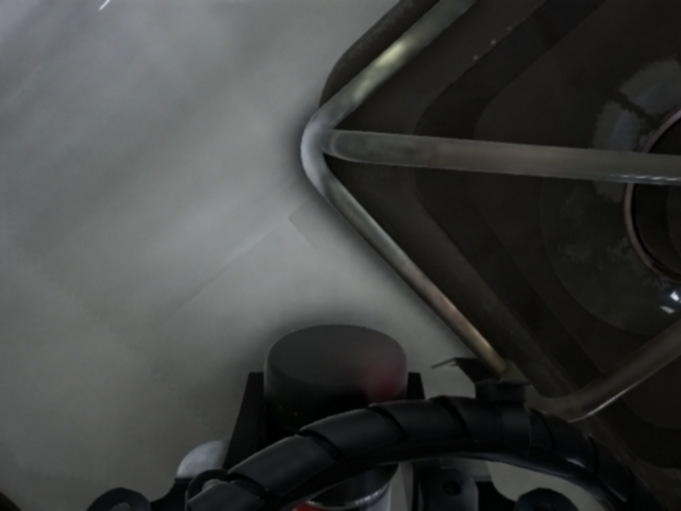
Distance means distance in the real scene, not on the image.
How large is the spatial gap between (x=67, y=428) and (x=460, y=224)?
15.9cm

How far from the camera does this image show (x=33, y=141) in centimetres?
13.9

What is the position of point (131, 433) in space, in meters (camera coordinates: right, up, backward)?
(-0.075, -0.064, -0.175)

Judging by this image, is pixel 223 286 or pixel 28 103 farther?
pixel 223 286

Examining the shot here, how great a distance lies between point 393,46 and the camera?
138 mm

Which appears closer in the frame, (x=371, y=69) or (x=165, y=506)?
(x=165, y=506)

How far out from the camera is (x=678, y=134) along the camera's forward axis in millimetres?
159

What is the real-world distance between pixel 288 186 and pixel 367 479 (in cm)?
8.8

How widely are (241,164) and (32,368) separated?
0.102 metres

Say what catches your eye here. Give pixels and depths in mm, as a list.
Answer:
- grate (592, 160): 118 mm

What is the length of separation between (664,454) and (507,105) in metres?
0.162

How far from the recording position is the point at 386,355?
0.446ft

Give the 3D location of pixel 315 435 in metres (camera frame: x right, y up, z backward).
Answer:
(-0.005, -0.033, -0.089)

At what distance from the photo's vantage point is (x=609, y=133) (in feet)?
0.557

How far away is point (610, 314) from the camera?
19.1 centimetres

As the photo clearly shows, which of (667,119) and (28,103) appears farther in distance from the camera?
(667,119)

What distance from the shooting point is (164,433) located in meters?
0.175

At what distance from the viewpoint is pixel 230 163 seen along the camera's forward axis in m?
0.151
